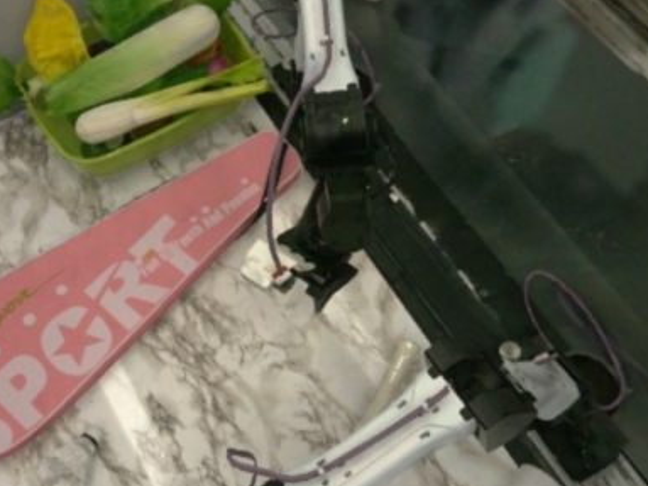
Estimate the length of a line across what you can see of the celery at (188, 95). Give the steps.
Actual size: about 30.3 cm
Edges: (76, 127), (263, 74)
Size in pixels = sqrt((263 - 76)^2 + (127 - 74)^2) = 194 px
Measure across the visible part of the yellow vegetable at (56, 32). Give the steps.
Actual size: about 8.8 cm
Edges: (27, 47), (77, 22)
Size in pixels = sqrt((77 - 27)^2 + (47 - 22)^2) = 56 px
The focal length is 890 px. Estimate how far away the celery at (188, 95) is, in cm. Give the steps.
Distance = focal length * actual size / size in pixels = 890 * 30.3 / 194 = 139.0 cm
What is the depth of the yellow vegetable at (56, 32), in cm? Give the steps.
Distance = focal length * actual size / size in pixels = 890 * 8.8 / 56 = 139.9 cm
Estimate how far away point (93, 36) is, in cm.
150.4
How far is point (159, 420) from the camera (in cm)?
121.9
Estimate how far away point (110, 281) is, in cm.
130.1
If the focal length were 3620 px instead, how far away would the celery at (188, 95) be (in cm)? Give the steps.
Distance = focal length * actual size / size in pixels = 3620 * 30.3 / 194 = 565.4 cm
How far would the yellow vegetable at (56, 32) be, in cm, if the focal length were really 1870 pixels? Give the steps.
Distance = focal length * actual size / size in pixels = 1870 * 8.8 / 56 = 293.9 cm
